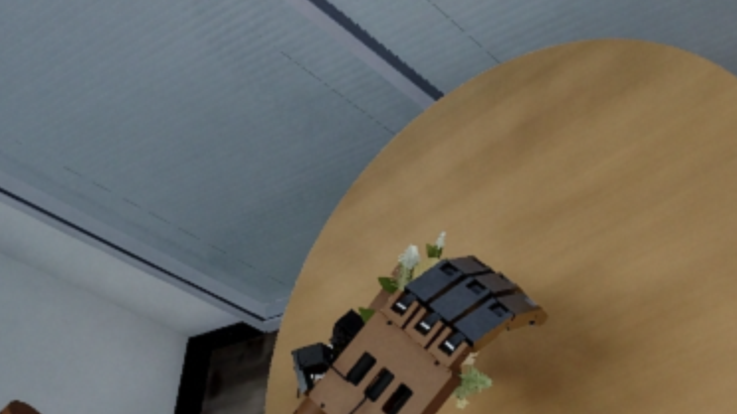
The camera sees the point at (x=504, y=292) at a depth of 1.19 m.
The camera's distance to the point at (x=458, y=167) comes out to 1.81 m.
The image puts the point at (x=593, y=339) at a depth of 1.46 m.
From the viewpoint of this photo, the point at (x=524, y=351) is 1.53 m away.
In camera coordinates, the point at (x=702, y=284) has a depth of 1.38 m.
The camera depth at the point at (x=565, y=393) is 1.45 m.
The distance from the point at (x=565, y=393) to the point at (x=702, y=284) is 0.24 m.
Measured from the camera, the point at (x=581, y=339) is 1.47 m away.
